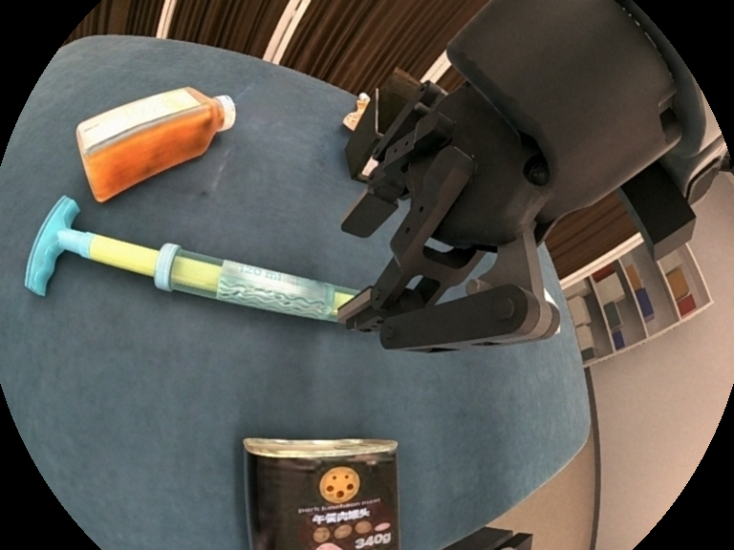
- the camera and the orange bottle near [122, 146] less than 2 inches apart?
- No.
- How far off is the orange bottle near [122, 146] from the yellow cyan tube near [227, 280]?
- 5.5 inches.
- What's the depth to the yellow cyan tube near [227, 280]?
- 6.0 inches.
- distance from camera to point [316, 321]?
- 8.0 inches.
- Taking 3 inches as the threshold, is point [127, 236] beyond it from the camera?
- Yes.
